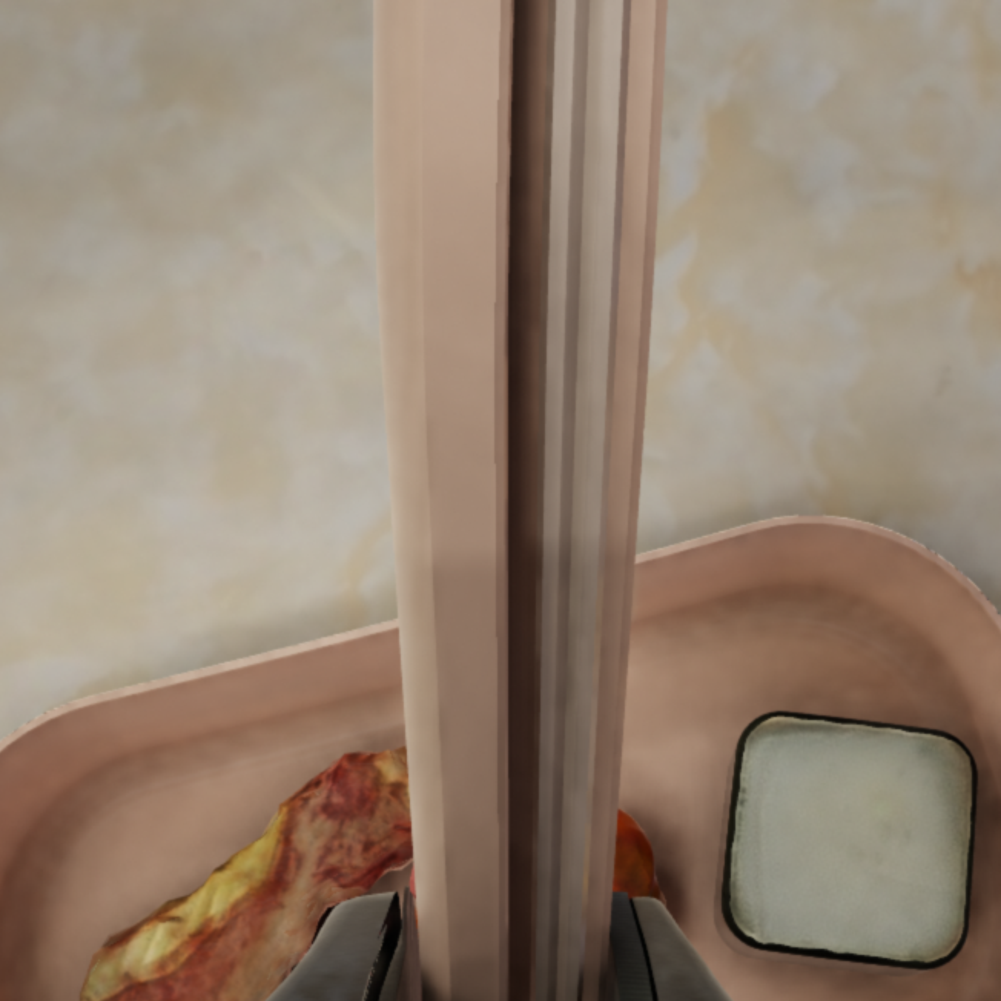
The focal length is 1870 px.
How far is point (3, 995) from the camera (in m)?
0.332
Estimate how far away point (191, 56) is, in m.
0.397
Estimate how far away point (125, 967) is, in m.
0.320
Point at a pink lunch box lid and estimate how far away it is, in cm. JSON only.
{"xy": [538, 481], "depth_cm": 9.1}
